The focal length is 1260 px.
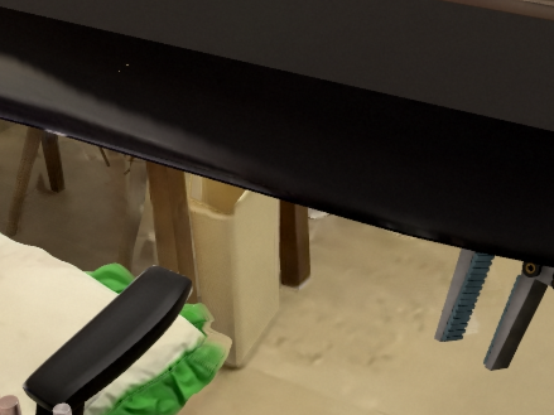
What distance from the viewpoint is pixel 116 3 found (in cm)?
51.9

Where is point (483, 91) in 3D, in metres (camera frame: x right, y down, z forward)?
(0.073, -0.041, 0.439)

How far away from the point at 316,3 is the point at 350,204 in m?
0.118

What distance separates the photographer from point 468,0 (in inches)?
16.94

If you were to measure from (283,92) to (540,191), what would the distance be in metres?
0.122

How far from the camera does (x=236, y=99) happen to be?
0.562 metres

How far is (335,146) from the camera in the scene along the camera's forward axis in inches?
21.37

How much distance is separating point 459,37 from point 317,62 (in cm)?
6.3

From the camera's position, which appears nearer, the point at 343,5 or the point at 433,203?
the point at 343,5

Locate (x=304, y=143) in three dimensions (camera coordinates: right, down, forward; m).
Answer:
(0.012, -0.028, 0.551)

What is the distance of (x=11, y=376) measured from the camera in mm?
1391

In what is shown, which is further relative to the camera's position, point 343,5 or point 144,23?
point 144,23

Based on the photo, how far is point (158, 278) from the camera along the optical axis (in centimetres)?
133.9

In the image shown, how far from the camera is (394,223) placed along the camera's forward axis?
1.785 feet

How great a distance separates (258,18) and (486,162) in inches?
4.25

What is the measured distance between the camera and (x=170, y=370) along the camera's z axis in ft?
4.860
